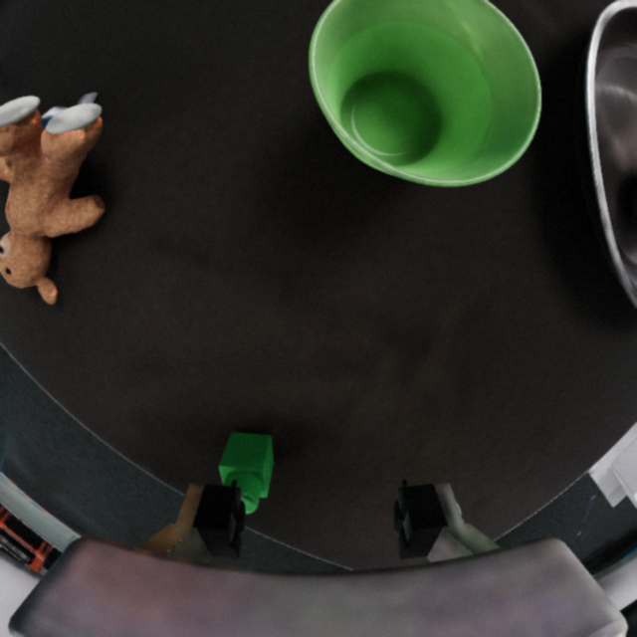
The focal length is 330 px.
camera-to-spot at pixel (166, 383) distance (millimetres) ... 215
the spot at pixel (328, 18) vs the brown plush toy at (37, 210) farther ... brown plush toy at (37, 210)
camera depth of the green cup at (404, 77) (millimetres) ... 135
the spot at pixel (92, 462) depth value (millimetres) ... 1066
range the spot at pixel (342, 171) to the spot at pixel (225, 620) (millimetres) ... 178
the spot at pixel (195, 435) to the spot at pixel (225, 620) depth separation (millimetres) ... 206
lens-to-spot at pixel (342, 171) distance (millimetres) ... 162
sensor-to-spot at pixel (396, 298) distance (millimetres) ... 187
